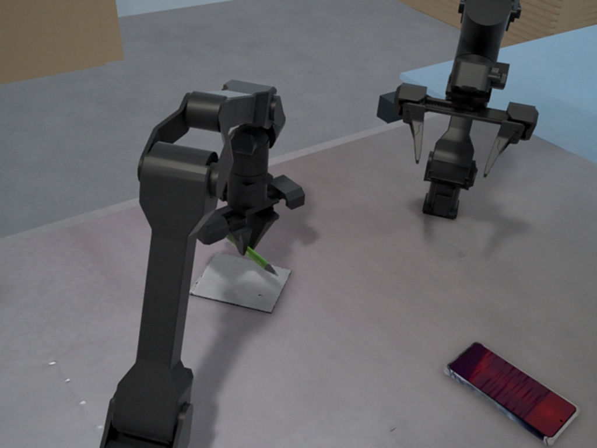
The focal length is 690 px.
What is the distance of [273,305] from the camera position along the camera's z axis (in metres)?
1.062

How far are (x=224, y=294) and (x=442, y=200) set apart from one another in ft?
1.489

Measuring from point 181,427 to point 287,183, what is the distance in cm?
43.9

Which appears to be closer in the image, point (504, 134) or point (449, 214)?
point (504, 134)

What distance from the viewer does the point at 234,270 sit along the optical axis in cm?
112.2

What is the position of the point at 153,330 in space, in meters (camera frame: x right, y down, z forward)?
(-0.151, 0.111, 0.718)

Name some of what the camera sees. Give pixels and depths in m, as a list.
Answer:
- green pencil (259, 261): 1.040 m
- smartphone (478, 366): 0.980 m

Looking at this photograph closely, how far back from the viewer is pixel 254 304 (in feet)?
3.477

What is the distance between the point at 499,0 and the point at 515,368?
502 mm

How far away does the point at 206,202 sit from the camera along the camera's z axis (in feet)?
2.242

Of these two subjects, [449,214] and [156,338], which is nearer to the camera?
[156,338]

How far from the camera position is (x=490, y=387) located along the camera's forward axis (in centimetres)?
94.9

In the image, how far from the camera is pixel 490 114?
923 mm

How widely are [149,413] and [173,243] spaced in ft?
0.604

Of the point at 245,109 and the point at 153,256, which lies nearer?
the point at 153,256

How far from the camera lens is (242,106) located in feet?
2.659

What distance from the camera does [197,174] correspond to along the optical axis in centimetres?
67.1

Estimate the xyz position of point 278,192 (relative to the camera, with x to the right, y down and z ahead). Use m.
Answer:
(-0.030, -0.047, 1.042)
